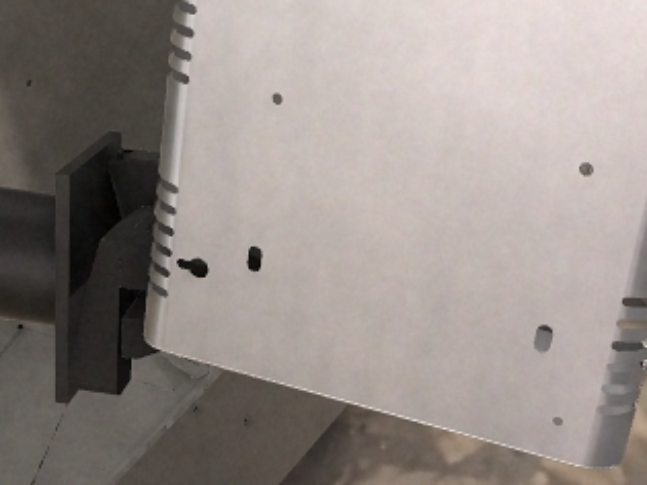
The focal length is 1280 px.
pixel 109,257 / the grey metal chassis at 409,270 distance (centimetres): 14.1
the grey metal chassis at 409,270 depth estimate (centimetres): 44.6
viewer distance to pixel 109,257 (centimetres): 52.5
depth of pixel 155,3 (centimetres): 87.5
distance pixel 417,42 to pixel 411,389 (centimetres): 12.5
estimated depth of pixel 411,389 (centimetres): 46.0
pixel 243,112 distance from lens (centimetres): 44.7
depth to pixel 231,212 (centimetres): 46.1
